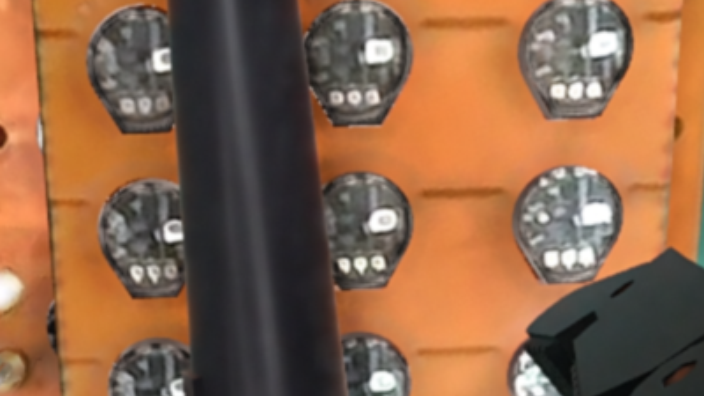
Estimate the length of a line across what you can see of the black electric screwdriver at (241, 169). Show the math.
Actual size ≈ 3.1 cm
Opposite edges: (178, 177), (318, 161)
Size in pixels = √((318 - 178)² + (177 - 161)²) = 141 px
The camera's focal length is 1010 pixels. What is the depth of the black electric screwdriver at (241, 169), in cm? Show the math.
Distance = focal length × actual size / size in pixels = 1010 × 3.1 / 141 = 22.2 cm
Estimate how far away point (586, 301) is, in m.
0.16
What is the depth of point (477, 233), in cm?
24.5
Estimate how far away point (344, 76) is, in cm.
23.4
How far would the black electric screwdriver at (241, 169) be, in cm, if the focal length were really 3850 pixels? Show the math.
Distance = focal length × actual size / size in pixels = 3850 × 3.1 / 141 = 84.6 cm
